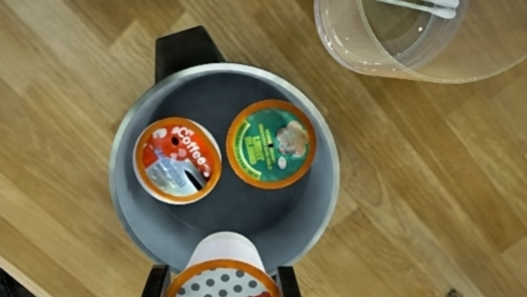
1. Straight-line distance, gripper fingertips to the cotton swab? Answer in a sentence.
Distance is 19.7 centimeters.
